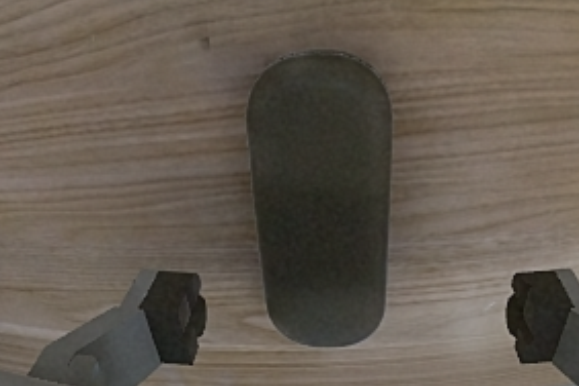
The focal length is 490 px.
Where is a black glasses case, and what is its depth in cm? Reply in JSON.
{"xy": [345, 134], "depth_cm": 19.9}
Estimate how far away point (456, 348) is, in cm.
29.4
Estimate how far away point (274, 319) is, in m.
0.242
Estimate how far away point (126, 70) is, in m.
0.224
